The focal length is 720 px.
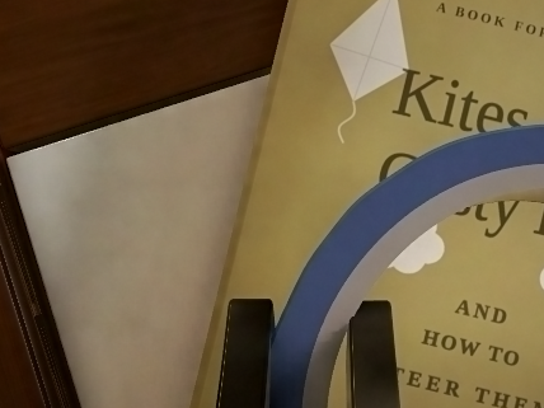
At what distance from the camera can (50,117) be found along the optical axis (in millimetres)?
228

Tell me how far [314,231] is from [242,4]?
82 millimetres

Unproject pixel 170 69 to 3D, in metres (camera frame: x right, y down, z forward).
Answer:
(-0.031, -0.042, 0.226)

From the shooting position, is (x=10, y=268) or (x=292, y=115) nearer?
(x=292, y=115)

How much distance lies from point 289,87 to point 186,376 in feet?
0.315

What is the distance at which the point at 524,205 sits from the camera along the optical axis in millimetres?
183

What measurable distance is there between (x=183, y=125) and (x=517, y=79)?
101 millimetres

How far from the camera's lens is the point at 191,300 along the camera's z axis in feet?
0.735

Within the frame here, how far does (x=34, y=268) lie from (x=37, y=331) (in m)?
0.021

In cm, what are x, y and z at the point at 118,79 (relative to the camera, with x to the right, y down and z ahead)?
(-4.7, -3.9, 22.7)

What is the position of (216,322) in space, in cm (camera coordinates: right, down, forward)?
(-1.5, 3.2, 19.2)

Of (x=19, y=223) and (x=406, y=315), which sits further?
(x=19, y=223)

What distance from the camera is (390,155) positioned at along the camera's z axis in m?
0.186

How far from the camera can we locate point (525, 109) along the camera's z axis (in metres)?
0.183

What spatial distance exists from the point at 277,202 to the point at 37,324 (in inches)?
3.41

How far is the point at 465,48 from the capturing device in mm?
184

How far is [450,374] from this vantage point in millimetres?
184

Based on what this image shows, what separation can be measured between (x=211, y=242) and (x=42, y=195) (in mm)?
54

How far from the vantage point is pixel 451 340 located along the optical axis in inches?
7.24

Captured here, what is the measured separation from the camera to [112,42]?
0.228 metres
